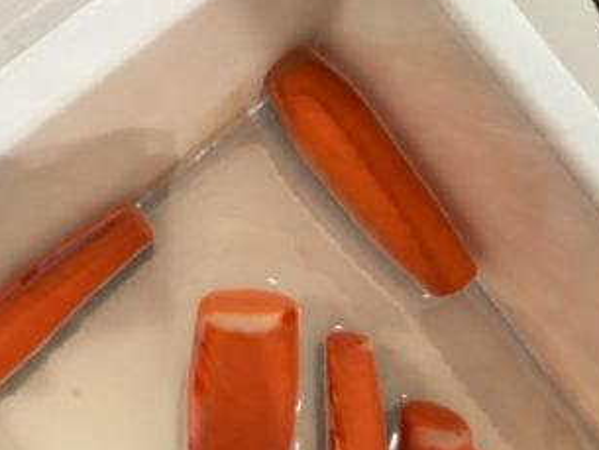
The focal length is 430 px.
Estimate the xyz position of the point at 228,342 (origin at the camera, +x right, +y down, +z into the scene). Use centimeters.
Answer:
(-1.9, 3.0, 11.2)

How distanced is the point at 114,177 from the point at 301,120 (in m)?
0.08

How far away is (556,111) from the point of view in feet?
0.39

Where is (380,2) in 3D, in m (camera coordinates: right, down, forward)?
(0.024, -0.069, 0.132)

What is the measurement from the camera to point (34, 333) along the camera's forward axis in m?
0.17

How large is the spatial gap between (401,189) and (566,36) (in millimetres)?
121

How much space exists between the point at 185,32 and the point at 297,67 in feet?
0.20

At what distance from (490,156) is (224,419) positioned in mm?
110

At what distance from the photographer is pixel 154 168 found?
175 mm

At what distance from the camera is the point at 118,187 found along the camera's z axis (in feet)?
0.55

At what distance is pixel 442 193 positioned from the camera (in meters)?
0.18

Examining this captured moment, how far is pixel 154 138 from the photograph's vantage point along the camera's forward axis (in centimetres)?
15.6

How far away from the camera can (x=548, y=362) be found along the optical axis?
0.21 metres

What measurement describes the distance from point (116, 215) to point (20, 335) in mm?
62

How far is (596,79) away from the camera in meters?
0.22

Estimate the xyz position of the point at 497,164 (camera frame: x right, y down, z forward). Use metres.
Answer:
(0.061, -0.020, 0.141)

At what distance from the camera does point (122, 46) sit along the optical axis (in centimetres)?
10.8

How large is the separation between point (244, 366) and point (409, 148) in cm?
11.3
